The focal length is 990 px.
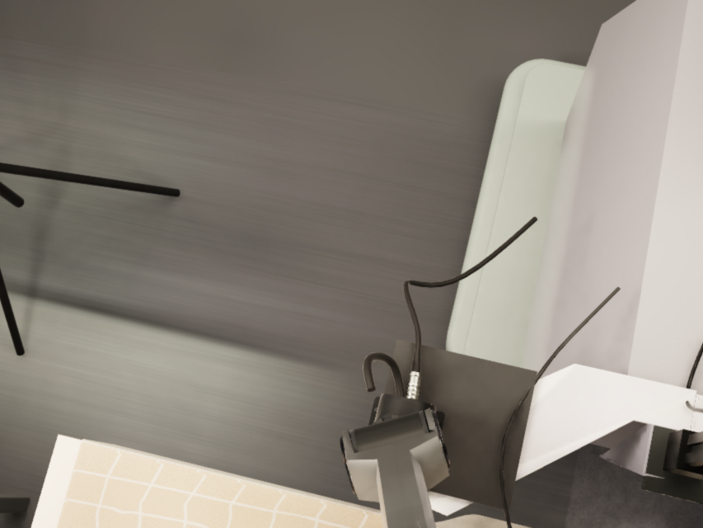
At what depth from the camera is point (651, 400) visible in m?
1.09

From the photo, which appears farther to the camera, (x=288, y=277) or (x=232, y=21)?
(x=232, y=21)

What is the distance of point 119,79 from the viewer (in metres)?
2.04

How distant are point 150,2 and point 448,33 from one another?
0.63 meters

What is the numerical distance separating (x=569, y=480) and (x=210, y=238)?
815 millimetres

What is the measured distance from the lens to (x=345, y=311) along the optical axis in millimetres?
1894

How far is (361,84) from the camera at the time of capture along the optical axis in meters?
2.00

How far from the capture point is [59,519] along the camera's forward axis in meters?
1.10

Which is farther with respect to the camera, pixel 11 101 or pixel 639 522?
pixel 11 101

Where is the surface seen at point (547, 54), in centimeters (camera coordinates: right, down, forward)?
(38.9, -41.6, 198.3)

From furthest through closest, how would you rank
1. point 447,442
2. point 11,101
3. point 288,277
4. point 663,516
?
1. point 11,101
2. point 288,277
3. point 663,516
4. point 447,442

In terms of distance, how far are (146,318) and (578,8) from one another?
105.5 centimetres

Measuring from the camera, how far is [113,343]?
75.33 inches

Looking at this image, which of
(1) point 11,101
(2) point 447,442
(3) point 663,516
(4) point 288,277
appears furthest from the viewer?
(1) point 11,101

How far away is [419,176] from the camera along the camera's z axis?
6.381ft

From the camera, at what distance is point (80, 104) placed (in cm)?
203.5

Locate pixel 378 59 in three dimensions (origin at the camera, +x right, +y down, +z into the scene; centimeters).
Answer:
(5.5, -41.1, 200.8)

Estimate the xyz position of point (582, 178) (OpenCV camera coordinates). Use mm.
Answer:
(318, -118, 1377)

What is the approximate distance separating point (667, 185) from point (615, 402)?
0.27m

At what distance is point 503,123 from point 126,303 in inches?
31.46

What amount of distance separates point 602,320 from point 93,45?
1.30 m

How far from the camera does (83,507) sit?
110.1cm

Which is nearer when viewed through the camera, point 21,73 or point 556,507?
point 556,507
